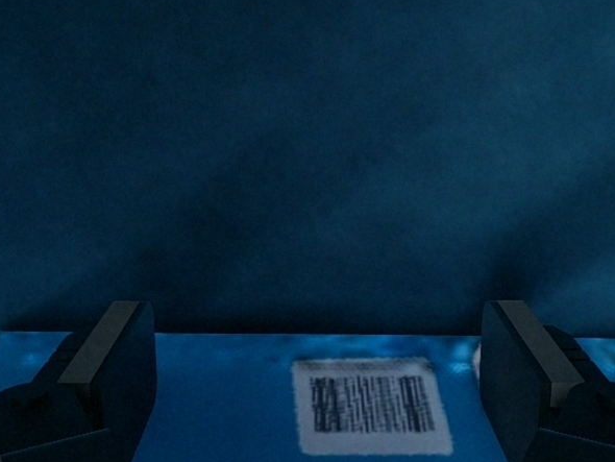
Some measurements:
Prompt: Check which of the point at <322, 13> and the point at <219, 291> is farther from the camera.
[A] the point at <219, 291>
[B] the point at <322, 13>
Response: A

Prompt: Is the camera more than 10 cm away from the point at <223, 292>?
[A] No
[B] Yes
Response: B

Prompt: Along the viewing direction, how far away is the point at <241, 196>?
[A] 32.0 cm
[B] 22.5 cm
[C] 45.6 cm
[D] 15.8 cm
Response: D

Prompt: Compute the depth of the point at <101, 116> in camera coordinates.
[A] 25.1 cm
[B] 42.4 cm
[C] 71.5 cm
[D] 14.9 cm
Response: D

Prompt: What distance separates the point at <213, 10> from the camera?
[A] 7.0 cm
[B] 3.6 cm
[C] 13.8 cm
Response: C

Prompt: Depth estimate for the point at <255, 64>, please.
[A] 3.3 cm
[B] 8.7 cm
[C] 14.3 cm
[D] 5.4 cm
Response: C

